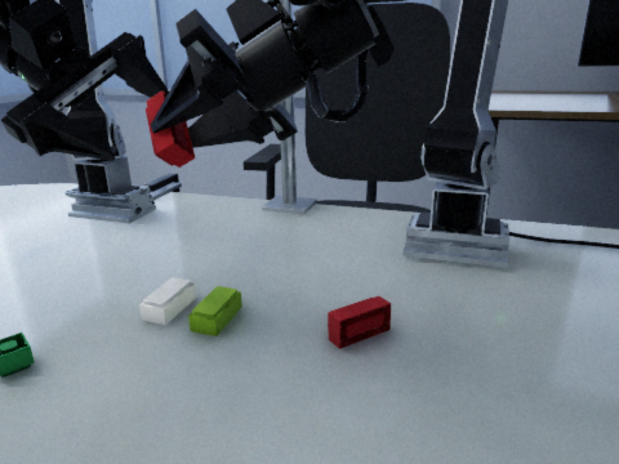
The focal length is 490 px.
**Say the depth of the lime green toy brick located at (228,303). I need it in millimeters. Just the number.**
529

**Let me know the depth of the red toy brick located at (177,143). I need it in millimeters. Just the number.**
440

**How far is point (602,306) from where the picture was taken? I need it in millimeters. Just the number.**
563

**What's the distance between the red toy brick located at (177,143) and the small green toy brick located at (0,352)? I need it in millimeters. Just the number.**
256

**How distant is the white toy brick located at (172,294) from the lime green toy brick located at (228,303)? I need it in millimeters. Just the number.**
66

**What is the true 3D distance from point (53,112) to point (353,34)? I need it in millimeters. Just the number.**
283

